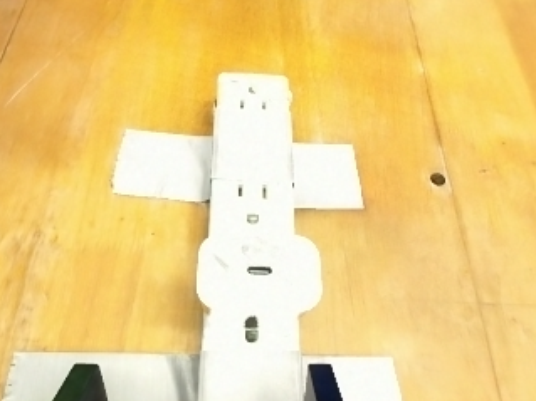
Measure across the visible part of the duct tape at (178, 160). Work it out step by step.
Physical size: about 14.9 cm
Edge pixels: (121, 148), (355, 163)
Size in the image = sqrt((355 - 121)^2 + (163 - 148)^2) = 234 px
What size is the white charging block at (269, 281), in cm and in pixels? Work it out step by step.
Physical size: about 4.1 cm
Edge pixels: (196, 281), (320, 281)
Size in the image = 320 - 196 = 124 px
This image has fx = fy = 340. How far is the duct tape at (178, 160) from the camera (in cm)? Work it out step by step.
Depth = focal length * physical size / size in the image = 340 * 14.9 / 234 = 21.6 cm
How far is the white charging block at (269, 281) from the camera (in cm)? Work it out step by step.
Depth = focal length * physical size / size in the image = 340 * 4.1 / 124 = 11.2 cm
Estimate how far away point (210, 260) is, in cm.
11.4
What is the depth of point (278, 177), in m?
0.176
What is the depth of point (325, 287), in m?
0.185
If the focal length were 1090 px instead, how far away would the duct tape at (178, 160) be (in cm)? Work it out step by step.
Depth = focal length * physical size / size in the image = 1090 * 14.9 / 234 = 69.4 cm
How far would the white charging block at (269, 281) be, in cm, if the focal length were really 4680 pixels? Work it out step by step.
Depth = focal length * physical size / size in the image = 4680 * 4.1 / 124 = 154.7 cm
